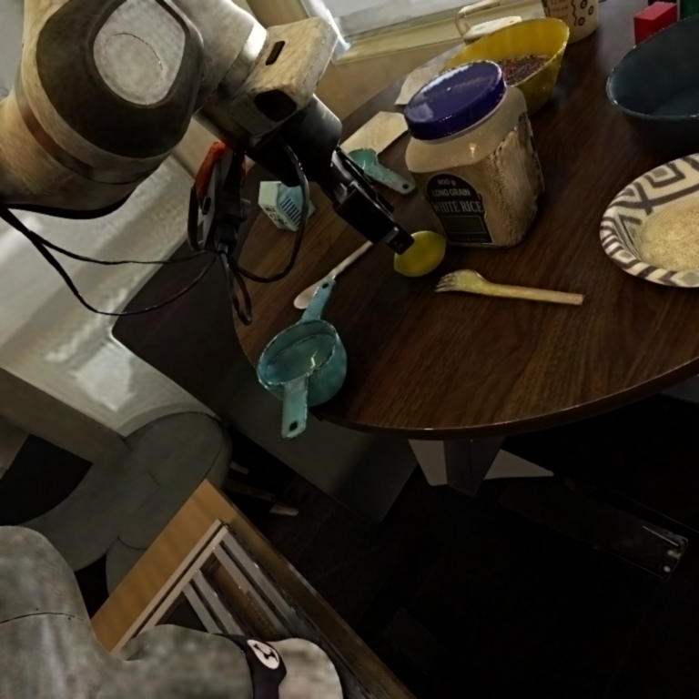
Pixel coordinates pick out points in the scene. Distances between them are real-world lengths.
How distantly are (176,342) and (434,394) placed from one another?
1.294m

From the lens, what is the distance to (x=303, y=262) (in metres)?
0.682

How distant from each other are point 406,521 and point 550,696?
0.563 m

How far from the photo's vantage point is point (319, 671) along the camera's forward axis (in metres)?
0.520

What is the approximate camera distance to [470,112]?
411mm

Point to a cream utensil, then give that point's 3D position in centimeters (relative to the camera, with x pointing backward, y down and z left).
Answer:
(469, 285), at (-48.2, -6.5, -12.0)

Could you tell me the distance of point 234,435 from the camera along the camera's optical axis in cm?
214.7

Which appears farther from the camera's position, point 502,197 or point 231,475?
point 231,475

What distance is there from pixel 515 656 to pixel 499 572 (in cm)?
19.7

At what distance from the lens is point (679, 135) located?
0.428 metres

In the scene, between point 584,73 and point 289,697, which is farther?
point 584,73

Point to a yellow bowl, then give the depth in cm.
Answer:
(528, 32), 64.8 cm

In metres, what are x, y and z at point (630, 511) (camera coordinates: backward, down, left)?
(-1.242, 0.419, -0.728)

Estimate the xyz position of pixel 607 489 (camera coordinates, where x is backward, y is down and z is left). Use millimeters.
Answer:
(-719, 210, -387)

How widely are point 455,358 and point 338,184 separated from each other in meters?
0.192

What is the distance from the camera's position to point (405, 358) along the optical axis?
485mm

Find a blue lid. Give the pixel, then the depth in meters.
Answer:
(451, 109), 0.418 meters

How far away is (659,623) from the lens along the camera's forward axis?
1.095 meters

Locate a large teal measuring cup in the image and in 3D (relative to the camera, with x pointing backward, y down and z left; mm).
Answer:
(319,384), at (-455, 33, 29)

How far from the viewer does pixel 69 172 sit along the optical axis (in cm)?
31.6

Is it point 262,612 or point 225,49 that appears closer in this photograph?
point 225,49

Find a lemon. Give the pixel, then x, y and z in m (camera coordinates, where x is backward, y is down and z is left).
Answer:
(424, 249), at (-0.510, -0.106, -0.080)
